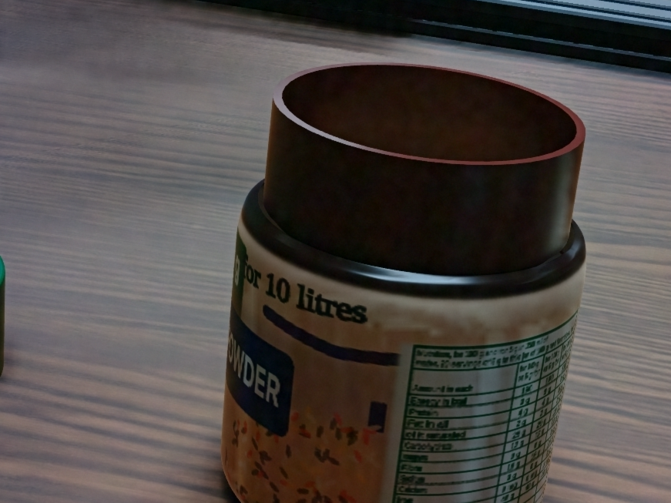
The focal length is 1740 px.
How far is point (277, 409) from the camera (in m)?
0.320
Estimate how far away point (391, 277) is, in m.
0.304
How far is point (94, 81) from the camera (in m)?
0.586
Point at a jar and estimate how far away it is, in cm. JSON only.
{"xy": [355, 360], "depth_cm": 30.9}
